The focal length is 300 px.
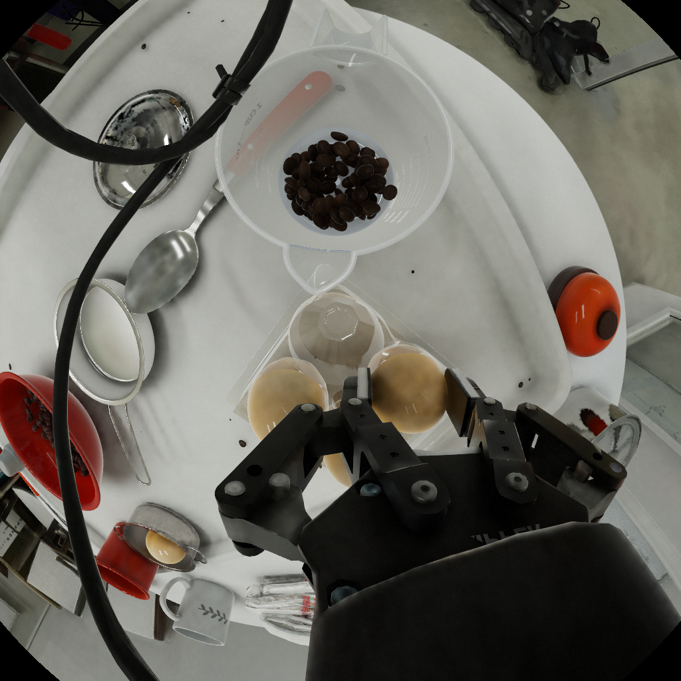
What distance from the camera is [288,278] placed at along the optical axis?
0.186 metres

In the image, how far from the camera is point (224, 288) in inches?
7.37

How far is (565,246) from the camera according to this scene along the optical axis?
180 millimetres

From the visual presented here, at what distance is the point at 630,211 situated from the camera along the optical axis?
784mm

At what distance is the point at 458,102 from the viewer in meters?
0.149

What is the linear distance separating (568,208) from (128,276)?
316mm

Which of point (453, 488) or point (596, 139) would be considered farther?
point (596, 139)

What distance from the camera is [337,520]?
0.215 feet

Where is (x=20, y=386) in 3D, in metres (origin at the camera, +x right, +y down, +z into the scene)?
(-0.330, 0.047, 0.186)

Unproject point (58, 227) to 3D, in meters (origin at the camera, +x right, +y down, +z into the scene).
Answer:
(-0.238, -0.095, 0.164)

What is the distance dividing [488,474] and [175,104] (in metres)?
0.256

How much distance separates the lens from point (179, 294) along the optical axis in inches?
7.39

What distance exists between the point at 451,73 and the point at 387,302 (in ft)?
0.565

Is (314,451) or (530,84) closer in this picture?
(314,451)

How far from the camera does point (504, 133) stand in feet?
0.507

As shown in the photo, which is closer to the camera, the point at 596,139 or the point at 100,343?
the point at 100,343

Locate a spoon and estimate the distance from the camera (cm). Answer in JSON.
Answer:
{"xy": [162, 274], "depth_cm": 17.3}

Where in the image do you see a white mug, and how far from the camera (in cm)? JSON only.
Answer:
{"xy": [207, 596], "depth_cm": 30.8}

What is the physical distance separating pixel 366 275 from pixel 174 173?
14.5cm
